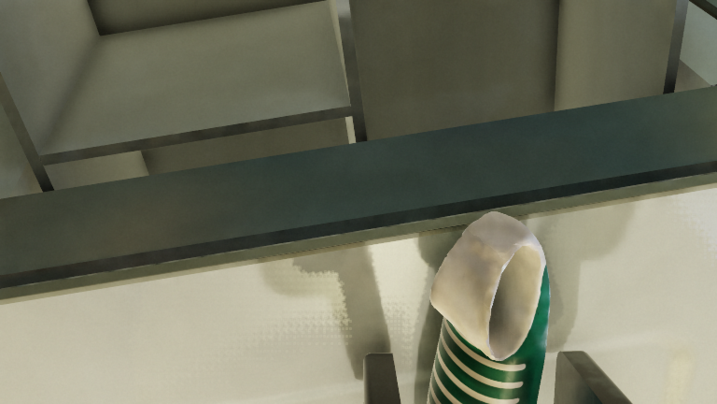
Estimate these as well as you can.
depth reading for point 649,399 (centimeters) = 19
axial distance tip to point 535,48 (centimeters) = 11
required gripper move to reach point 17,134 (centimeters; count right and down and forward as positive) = (-11, -6, +2)
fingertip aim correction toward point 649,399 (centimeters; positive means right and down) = (+5, +1)
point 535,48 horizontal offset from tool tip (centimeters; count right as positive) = +4
